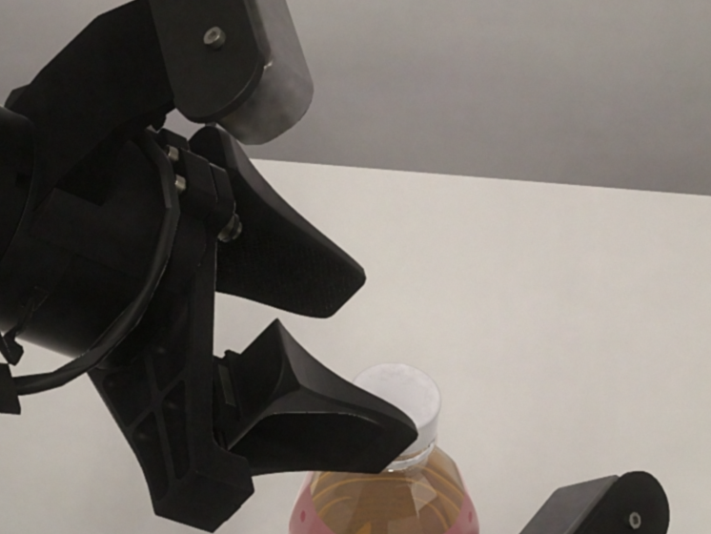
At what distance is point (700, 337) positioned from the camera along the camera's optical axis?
37.79 inches

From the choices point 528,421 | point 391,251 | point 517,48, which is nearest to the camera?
point 528,421

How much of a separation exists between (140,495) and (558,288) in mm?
241

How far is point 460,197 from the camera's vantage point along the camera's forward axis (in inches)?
40.42

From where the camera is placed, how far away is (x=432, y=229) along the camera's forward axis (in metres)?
1.009

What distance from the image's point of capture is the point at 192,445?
0.502 m

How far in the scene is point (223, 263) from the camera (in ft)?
1.992

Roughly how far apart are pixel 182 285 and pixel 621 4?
0.579 metres

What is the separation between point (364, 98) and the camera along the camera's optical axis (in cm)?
111.4

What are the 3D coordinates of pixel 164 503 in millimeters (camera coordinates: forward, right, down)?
(503, -49, 61)

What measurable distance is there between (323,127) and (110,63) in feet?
2.049

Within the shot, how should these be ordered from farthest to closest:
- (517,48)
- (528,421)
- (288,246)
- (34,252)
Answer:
(517,48) > (528,421) > (288,246) > (34,252)

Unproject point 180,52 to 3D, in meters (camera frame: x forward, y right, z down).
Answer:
(0.499, -0.044, -0.054)

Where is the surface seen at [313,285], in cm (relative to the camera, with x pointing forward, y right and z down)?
(62.2, -1.3, 0.6)

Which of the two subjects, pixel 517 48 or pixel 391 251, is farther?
pixel 517 48

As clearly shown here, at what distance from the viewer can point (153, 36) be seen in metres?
0.509

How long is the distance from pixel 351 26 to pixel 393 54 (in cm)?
3.0

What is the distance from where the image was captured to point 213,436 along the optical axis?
0.523 m

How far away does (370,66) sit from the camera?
109.8 cm

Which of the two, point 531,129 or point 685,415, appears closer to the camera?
point 685,415

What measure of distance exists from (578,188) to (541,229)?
3.9 centimetres

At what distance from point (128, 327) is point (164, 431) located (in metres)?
0.029

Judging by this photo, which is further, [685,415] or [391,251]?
[391,251]
